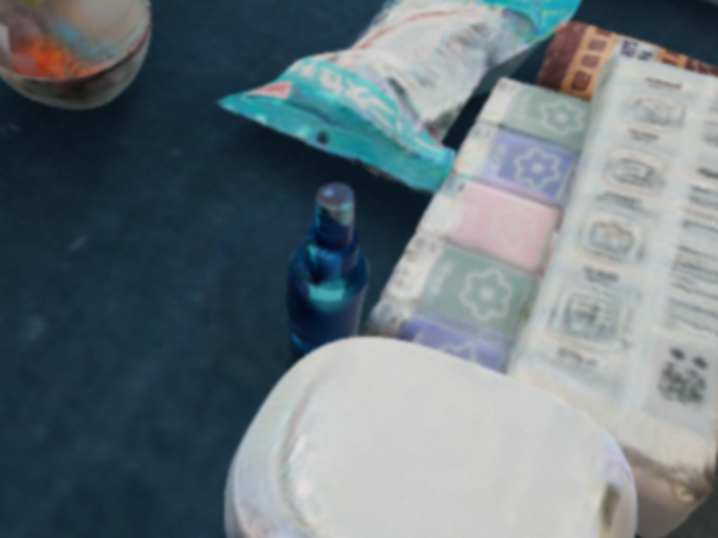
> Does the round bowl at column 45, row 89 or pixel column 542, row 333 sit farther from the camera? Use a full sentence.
Between the round bowl at column 45, row 89 and pixel column 542, row 333, the greater distance from the camera belongs to the round bowl at column 45, row 89.
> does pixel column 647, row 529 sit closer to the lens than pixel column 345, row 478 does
No
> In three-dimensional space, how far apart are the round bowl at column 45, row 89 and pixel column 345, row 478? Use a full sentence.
The vector from the round bowl at column 45, row 89 to pixel column 345, row 478 has a length of 37.4 cm.
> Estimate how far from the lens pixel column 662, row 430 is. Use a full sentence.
Pixel column 662, row 430 is at a depth of 39.1 cm.
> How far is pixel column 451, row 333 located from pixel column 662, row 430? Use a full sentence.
The 3D distance between pixel column 451, row 333 and pixel column 662, row 430 comes to 11.8 cm.
